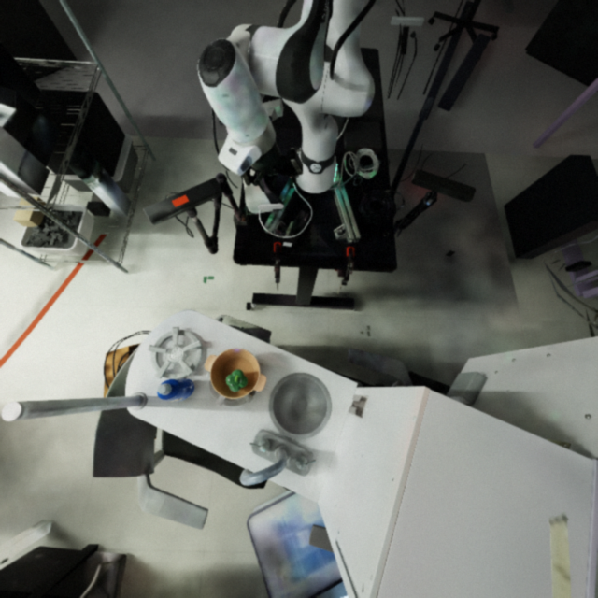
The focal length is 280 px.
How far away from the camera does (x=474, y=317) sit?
176.5cm

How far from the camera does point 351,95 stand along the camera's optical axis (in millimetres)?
714

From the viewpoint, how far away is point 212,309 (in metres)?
1.73

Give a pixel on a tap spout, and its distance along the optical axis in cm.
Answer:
(280, 463), 57.2 cm

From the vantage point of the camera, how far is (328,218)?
1073 mm

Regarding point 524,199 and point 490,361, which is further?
point 524,199

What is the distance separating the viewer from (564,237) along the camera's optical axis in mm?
1603

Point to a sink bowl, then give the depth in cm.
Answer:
(293,410), 79.8 cm

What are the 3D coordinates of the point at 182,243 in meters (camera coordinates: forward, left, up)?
(1.862, 0.770, 0.368)

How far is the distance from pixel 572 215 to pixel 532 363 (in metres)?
1.43

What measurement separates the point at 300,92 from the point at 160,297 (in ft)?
5.12

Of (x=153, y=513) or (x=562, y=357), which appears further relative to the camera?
(x=153, y=513)

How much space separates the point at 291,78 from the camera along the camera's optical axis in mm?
468

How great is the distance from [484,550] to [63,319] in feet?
6.96

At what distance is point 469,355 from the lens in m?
1.69

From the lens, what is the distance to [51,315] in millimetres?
1686

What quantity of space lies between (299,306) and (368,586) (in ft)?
4.54

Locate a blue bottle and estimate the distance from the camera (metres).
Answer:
[186, 391], 0.685 metres

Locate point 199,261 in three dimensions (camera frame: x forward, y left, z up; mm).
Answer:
(1826, 646, 246)

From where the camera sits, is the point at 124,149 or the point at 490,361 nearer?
the point at 490,361
